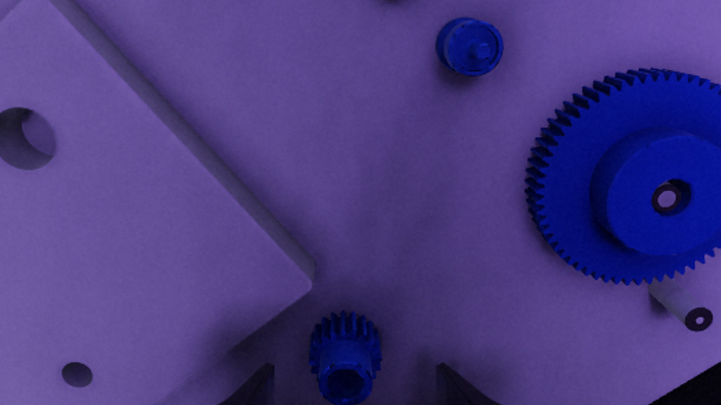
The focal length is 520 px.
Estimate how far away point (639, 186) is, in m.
0.13
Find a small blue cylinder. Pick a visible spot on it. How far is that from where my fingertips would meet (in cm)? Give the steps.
Where the fingertips would meet: at (355, 385), depth ≈ 14.3 cm
Small blue cylinder: at (464, 45), depth ≈ 12.9 cm
Forward = object depth − fingertip depth = 12.9 − 14.3 = -1.4 cm
Right of the fingertips ≈ 2.7 cm
Down from the fingertips ≈ -9.1 cm
Distance = √(forward² + right² + down²) = √((-1.4)² + 2.7² + (-9.1)²) = 9.6 cm
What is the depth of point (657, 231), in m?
0.14
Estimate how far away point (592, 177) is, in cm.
14.2
